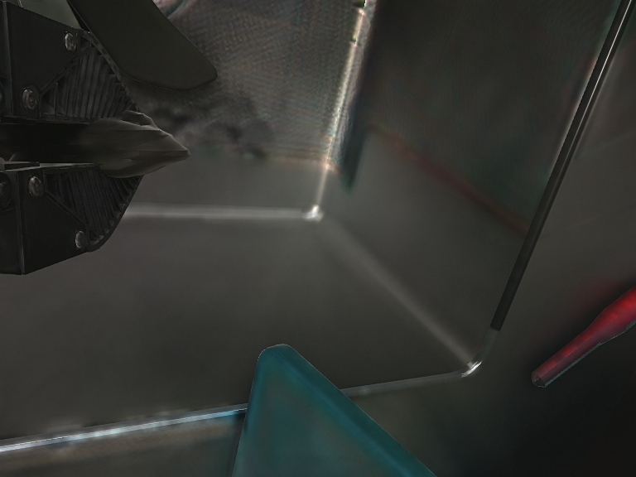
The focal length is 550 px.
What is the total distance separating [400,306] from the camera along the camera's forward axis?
1.092ft

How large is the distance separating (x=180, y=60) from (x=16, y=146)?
183 mm

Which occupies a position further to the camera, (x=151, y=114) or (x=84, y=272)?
(x=151, y=114)

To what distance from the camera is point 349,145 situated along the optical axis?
0.40 metres

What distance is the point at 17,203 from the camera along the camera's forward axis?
0.12 m

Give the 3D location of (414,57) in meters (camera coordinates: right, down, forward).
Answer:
(0.058, -0.110, 0.335)

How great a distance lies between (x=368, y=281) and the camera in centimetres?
35.8

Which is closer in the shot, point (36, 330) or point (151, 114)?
point (36, 330)

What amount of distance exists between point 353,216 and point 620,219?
17.0cm

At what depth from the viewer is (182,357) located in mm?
247

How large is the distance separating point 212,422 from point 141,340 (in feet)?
0.18

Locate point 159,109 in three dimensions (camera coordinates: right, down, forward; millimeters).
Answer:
(-99, -81, 346)

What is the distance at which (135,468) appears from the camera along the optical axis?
213 mm

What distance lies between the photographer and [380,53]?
0.36 meters

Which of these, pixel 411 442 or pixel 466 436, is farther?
pixel 466 436

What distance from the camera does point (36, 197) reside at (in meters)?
0.13

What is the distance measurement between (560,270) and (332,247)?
0.16m

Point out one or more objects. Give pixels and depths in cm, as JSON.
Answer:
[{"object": "slender handled utensil", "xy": [569, 355], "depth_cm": 30.2}]
